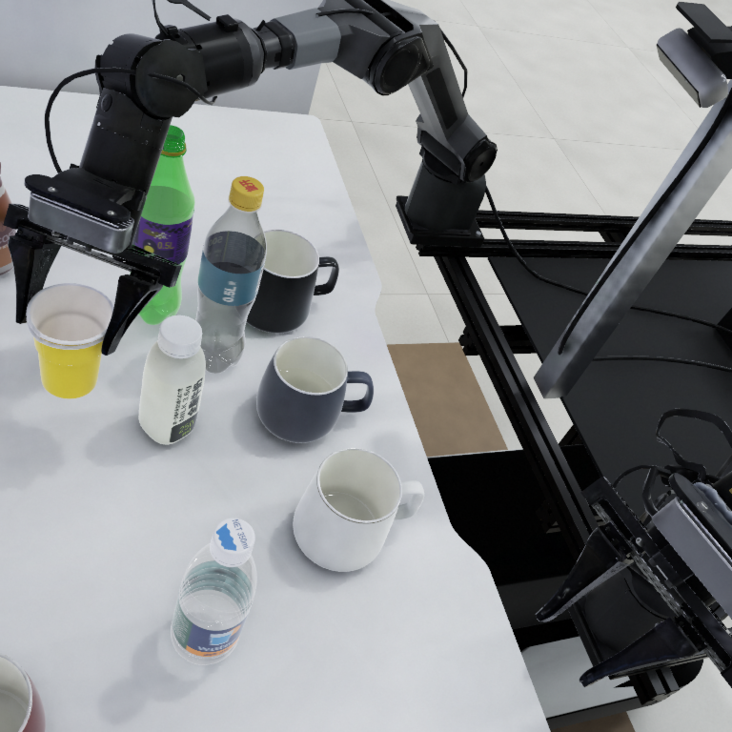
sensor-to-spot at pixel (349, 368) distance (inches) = 38
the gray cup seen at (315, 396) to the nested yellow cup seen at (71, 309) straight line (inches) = 10
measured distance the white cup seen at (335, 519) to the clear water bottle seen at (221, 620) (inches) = 6
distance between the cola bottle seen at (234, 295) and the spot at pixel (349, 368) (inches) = 8
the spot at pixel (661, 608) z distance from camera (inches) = 28
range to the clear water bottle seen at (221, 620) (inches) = 24
